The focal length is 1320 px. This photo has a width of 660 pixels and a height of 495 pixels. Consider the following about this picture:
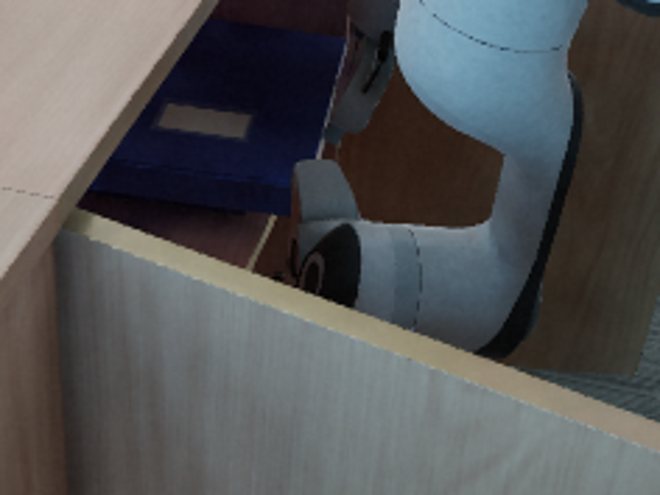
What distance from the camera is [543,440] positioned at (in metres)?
0.585

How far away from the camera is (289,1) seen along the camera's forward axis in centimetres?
153.4

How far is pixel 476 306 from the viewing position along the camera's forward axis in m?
0.969

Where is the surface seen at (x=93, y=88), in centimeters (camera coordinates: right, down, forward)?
(-13.0, -8.8, 72.7)

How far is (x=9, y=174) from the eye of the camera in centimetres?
65.4

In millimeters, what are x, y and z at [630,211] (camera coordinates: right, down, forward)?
(385, -46, 1673)

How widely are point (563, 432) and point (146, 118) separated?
2.734 ft

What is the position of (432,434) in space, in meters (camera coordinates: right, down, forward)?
(0.048, 0.087, 0.615)

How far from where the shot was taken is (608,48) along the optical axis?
5.041ft

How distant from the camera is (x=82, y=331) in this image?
27.20 inches

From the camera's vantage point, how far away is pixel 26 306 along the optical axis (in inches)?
25.05

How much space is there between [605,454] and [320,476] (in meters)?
0.158

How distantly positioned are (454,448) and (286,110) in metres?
0.797

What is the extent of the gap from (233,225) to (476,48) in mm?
582

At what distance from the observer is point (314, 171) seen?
1.100m

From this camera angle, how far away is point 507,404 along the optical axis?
1.915ft
